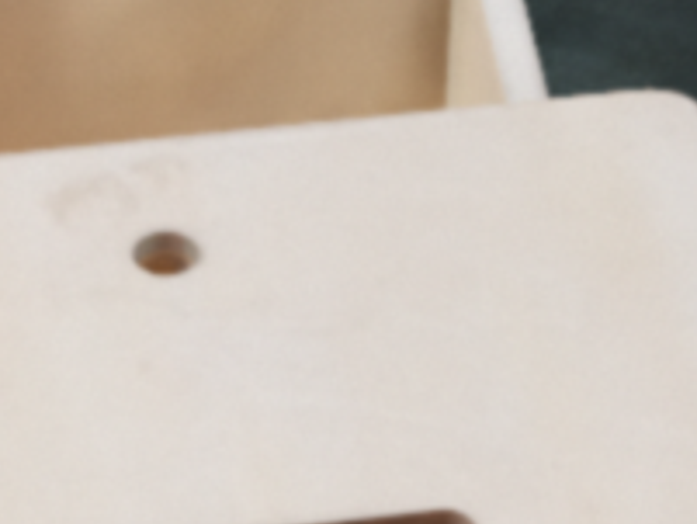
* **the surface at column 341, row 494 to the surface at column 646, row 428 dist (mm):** 38
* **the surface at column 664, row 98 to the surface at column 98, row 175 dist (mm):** 75
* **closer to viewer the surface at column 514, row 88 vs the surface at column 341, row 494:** surface at column 341, row 494
